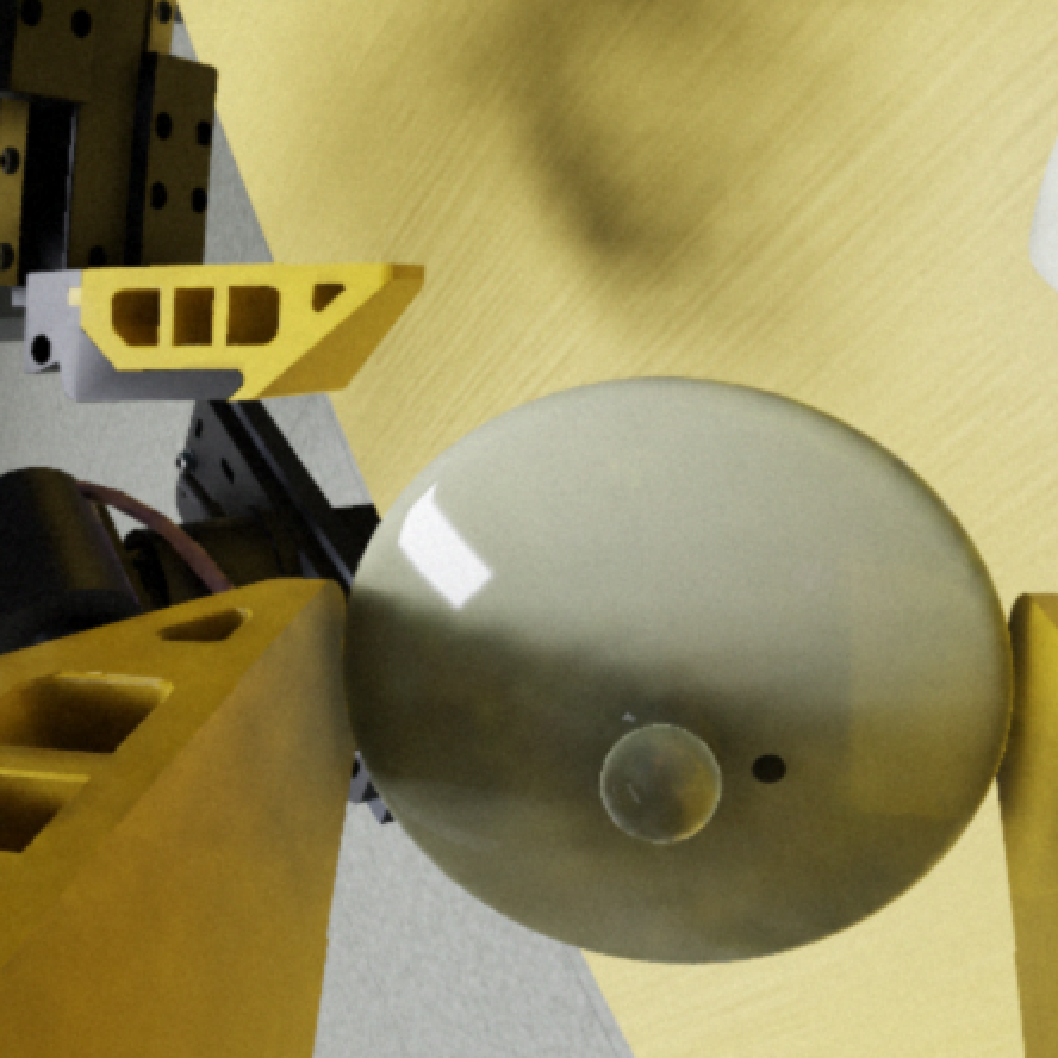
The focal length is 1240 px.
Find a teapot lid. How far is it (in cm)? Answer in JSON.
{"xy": [732, 785], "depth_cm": 9.2}
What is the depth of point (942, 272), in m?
0.280
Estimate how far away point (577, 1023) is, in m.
1.653
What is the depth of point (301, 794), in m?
0.086
